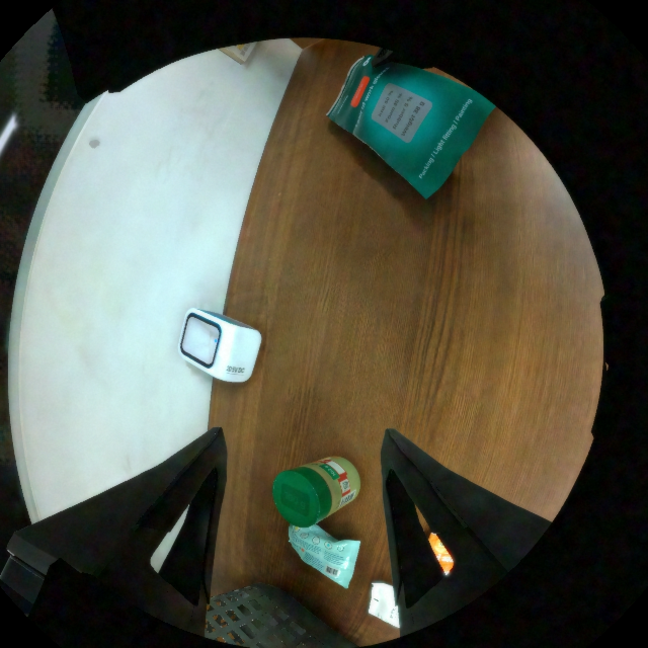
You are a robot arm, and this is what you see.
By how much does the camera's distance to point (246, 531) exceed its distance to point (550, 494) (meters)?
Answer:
By about 0.239 metres.
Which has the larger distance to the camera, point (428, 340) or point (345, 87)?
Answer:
That would be point (345, 87).
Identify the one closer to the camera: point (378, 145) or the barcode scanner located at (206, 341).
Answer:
Going with point (378, 145).
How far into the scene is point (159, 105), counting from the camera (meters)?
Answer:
0.349 metres, roughly.
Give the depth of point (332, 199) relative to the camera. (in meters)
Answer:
It's roughly 0.398 metres from the lens.
